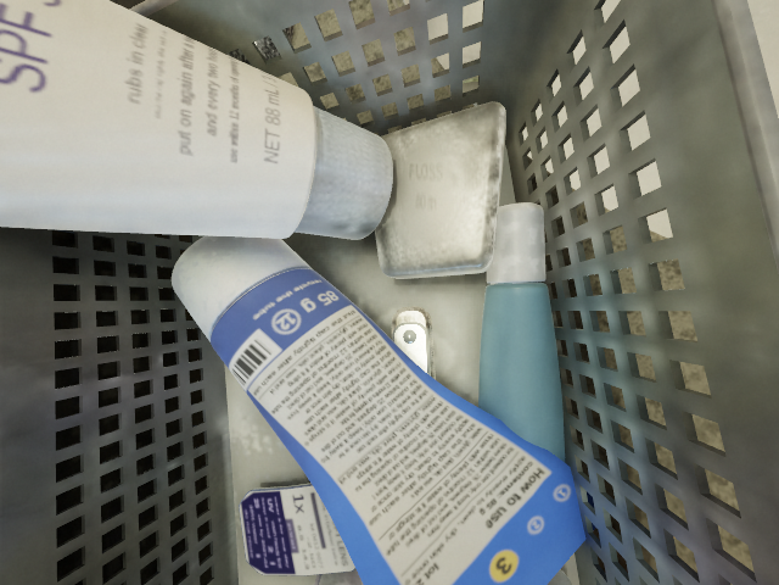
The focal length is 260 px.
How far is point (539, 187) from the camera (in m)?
0.076
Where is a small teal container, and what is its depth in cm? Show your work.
Position in the image: (525, 379)
Edges: (511, 204), (522, 438)
Size in the image = √((522 - 511)² + (438 - 204)²) = 234 px
Real size ≈ 6.9 cm
Depth = focal length × real size / size in the image = 260 × 6.9 / 234 = 7.7 cm
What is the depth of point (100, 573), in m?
0.077
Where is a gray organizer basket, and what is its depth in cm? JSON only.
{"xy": [729, 211], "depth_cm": 3.4}
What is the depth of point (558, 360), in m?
0.078
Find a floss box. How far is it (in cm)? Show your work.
Position in the image: (459, 160)
Edges: (434, 276), (444, 115)
Size in the image = √((444 - 434)² + (276 - 115)²) = 161 px
Real size ≈ 4.8 cm
Depth = focal length × real size / size in the image = 260 × 4.8 / 161 = 7.8 cm
